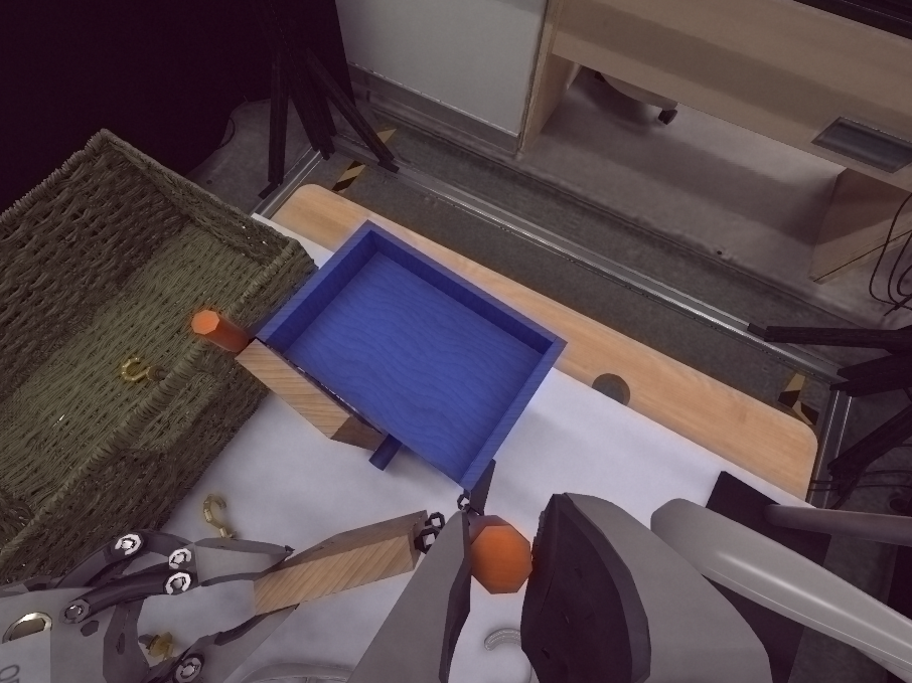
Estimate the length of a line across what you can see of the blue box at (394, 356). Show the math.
True size ≈ 16.9 cm
Endpoints: (294, 295), (511, 428)
Size in the image = √((511 - 294)² + (428 - 295)²) = 255 px
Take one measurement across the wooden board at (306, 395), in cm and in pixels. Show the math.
True size ≈ 13.5 cm
Endpoints: (247, 347), (374, 451)
Size in the image = √((374 - 247)² + (451 - 347)²) = 164 px
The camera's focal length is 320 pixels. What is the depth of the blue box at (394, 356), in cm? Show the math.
Depth = focal length · true size / size in the image = 320 · 16.9 / 255 = 21.2 cm
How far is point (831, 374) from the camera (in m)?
1.02
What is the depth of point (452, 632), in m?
0.07
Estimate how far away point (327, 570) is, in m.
0.17
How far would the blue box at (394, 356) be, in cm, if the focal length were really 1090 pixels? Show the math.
Depth = focal length · true size / size in the image = 1090 · 16.9 / 255 = 72.2 cm
